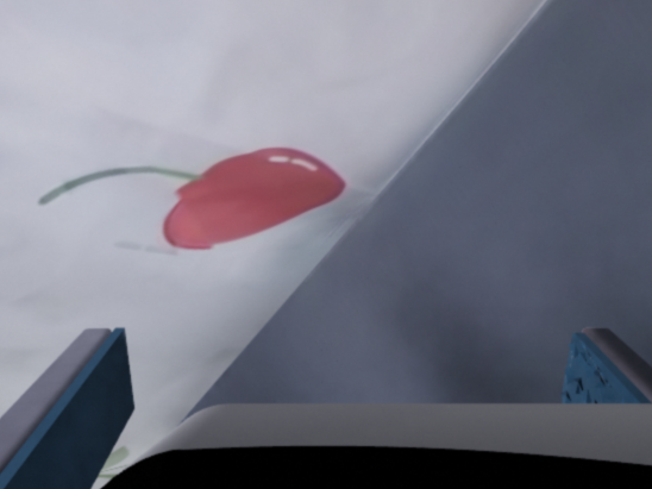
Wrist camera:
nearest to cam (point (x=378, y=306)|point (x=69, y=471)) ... point (x=69, y=471)
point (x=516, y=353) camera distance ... 26.6 cm
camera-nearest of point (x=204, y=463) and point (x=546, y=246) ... point (x=204, y=463)
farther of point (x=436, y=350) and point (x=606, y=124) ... point (x=436, y=350)
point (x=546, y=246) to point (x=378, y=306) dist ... 9.8 cm
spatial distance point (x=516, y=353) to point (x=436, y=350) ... 4.3 cm
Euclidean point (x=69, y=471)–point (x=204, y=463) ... 8.3 cm
